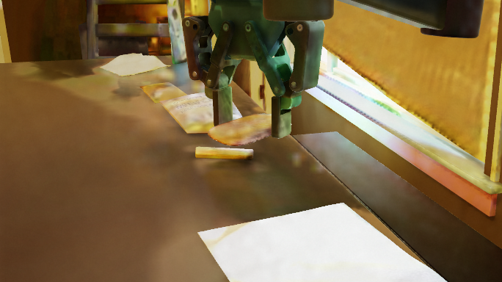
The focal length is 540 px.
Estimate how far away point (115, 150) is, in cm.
82.5
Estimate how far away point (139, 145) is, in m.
0.850
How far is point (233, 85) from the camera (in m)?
1.349
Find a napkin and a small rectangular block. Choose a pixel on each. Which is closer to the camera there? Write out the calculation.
Napkin: at (138, 62), depth ≈ 165.0 cm
Small rectangular block: at (205, 151), depth ≈ 78.4 cm
Depths: 78.4 < 165.0
Answer: small rectangular block
